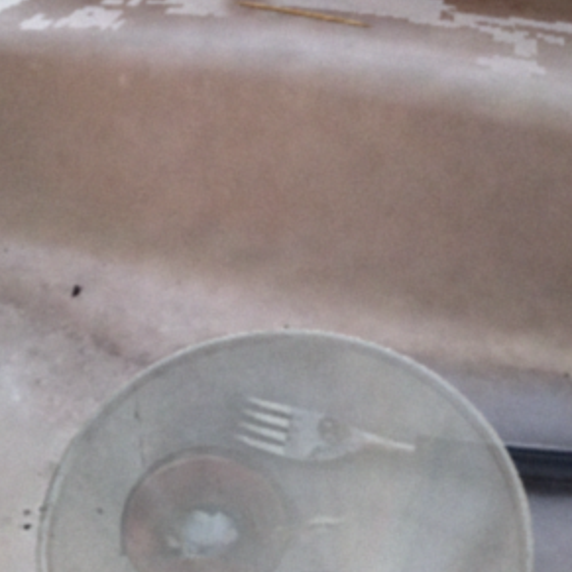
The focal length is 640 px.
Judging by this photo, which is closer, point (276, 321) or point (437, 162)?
point (437, 162)

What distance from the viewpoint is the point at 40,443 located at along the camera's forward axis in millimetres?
244

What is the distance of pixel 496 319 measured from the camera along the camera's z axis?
260 mm

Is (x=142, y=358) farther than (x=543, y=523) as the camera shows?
Yes

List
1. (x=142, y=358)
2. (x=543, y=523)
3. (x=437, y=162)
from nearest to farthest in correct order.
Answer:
(x=543, y=523)
(x=437, y=162)
(x=142, y=358)

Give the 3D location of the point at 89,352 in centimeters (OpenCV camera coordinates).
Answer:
(-8.6, 3.0, 27.1)

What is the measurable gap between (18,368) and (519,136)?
23.0 cm

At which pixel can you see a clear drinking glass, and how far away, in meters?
(327,535), 0.166 meters

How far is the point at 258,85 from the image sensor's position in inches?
9.46

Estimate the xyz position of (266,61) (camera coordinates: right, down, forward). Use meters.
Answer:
(-0.008, -0.086, 0.236)

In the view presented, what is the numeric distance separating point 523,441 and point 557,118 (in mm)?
123

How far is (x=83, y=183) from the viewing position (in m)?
0.299

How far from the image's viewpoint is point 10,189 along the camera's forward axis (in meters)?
0.315

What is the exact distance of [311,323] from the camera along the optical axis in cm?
27.2

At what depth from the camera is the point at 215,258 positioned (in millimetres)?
290

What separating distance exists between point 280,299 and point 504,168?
0.110 meters

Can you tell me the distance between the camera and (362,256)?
27.2cm

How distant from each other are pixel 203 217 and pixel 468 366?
13.3 cm
